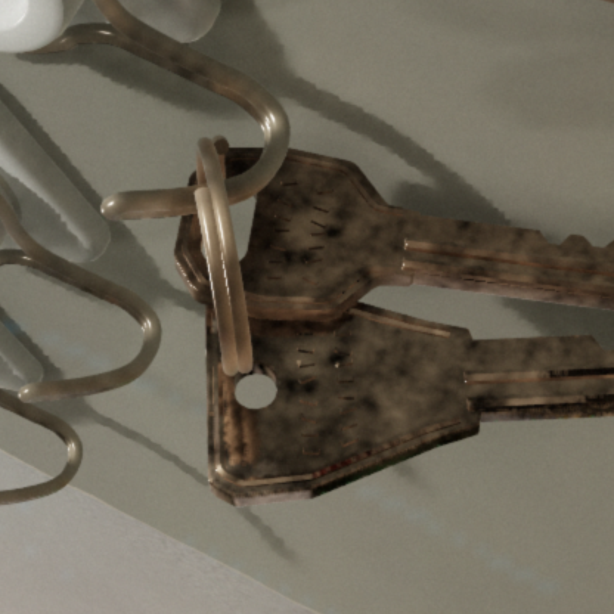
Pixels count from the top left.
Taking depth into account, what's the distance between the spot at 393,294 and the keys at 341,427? About 2.0 inches apart.
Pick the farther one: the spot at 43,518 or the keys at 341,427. The more distant is the spot at 43,518.
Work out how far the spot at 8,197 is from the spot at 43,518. ~6.8 inches
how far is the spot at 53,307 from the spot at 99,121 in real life roughly 2.4 inches
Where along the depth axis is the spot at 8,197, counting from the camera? Maybe 8.7 inches.
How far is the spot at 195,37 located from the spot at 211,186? Best guess: 1.0 inches.
